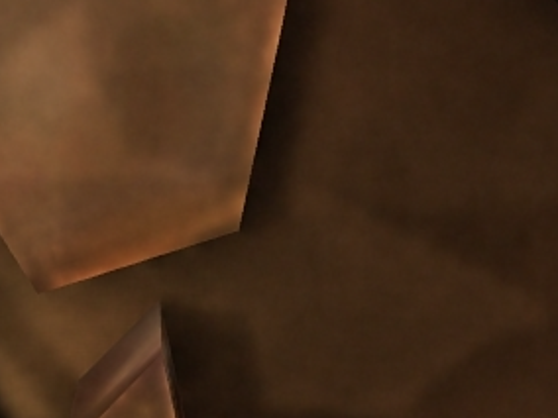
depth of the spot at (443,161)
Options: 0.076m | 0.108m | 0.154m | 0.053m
0.154m
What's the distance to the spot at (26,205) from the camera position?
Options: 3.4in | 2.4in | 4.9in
4.9in
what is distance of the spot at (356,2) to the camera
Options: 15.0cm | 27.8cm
15.0cm
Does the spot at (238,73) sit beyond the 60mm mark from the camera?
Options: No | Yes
Yes
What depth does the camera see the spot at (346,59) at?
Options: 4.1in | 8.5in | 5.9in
5.9in
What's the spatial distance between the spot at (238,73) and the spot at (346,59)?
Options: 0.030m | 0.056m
0.030m
